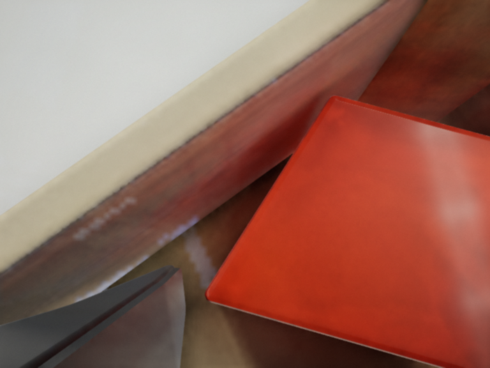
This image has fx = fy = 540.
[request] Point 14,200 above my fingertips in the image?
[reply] yes
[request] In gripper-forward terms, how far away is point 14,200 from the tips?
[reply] 0.024 m
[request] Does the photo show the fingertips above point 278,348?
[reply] yes
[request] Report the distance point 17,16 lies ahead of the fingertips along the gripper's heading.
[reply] 0.054 m
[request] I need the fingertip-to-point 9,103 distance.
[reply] 0.077 m
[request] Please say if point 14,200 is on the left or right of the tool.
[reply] left
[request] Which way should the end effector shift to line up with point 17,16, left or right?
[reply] left
